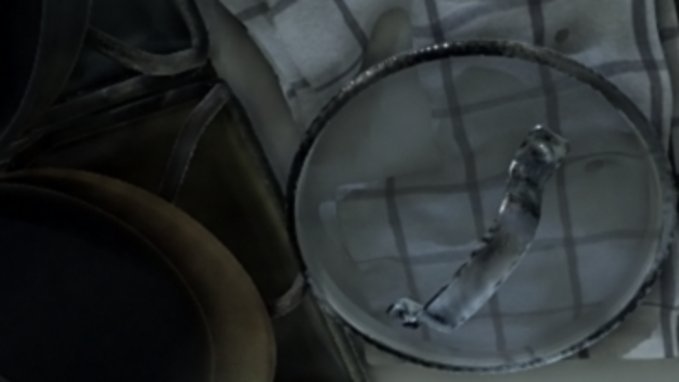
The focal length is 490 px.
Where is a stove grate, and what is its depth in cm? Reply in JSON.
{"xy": [188, 92], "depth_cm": 22.8}
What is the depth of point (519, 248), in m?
0.176
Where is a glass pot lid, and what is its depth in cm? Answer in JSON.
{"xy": [528, 150], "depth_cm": 19.0}
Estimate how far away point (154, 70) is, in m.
0.195
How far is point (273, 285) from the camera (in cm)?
28.8
